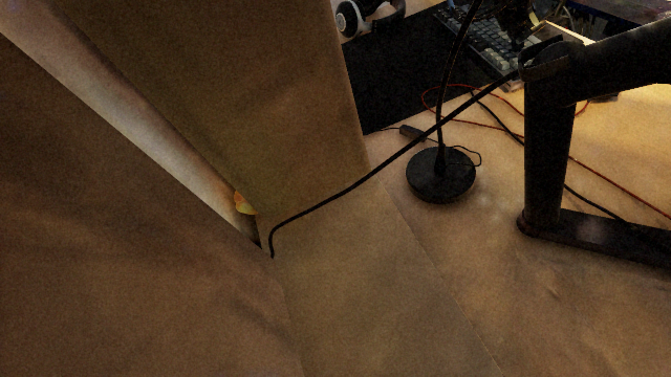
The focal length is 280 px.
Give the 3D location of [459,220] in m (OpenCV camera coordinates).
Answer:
(0.206, 0.053, 0.465)

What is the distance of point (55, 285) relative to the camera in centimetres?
13.6

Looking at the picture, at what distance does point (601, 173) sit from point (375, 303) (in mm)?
419

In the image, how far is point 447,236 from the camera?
1.493 ft

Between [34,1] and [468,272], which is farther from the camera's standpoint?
[468,272]

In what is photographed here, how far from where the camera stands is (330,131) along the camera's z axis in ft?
1.423

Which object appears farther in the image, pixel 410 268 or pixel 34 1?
pixel 410 268

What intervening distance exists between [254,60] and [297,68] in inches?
2.03

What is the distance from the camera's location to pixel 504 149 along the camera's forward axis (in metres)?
0.521

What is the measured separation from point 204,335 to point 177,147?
320 mm

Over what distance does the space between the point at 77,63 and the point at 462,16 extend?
1.920ft

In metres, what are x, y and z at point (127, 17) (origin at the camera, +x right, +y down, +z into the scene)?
(-0.188, -0.155, 0.253)

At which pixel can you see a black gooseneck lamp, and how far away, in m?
[452,183], 0.481 m

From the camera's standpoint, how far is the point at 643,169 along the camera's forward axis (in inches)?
17.35

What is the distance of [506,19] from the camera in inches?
21.88

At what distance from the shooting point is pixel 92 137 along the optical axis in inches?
8.06

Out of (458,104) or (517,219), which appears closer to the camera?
(517,219)

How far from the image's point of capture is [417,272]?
0.417 m

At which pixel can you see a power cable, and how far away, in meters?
(498,84), 0.262 meters
